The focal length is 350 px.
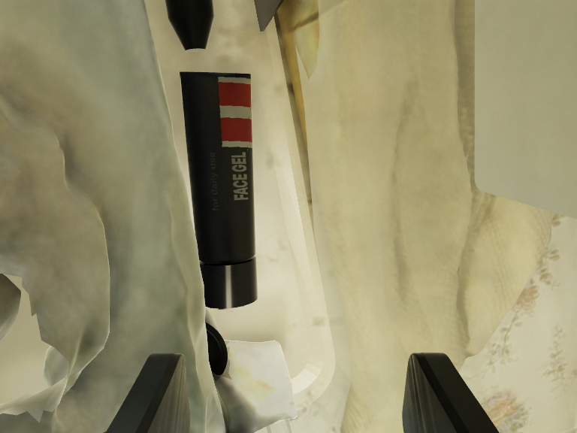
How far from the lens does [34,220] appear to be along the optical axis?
8.5cm

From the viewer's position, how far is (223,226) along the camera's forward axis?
0.596ft

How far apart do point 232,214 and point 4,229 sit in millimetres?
109

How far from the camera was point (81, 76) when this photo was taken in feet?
0.316

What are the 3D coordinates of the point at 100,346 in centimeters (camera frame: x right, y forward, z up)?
(-5.2, 9.7, -3.6)

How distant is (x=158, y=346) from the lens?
0.393 ft

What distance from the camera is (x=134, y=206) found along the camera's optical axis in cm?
10.8

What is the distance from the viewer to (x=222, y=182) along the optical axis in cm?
18.0

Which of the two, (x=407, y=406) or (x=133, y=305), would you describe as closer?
(x=407, y=406)

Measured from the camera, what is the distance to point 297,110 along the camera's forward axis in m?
0.209

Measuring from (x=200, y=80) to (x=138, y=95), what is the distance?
0.274ft

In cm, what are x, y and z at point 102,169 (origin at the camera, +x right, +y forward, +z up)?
(-5.5, 10.3, 1.4)

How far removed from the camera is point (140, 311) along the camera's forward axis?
11.6 centimetres

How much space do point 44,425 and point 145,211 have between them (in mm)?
67

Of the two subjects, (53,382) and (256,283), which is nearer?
(53,382)

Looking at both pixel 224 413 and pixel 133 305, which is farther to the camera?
pixel 224 413
